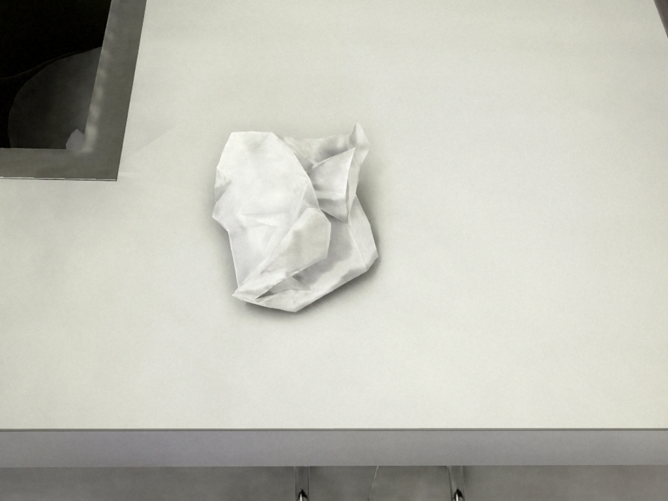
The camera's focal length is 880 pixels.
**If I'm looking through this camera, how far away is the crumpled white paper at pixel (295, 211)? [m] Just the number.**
0.373

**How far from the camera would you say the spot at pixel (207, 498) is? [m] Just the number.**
0.481

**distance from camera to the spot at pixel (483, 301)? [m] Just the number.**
0.402

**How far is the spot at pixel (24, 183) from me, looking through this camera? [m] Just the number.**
0.426

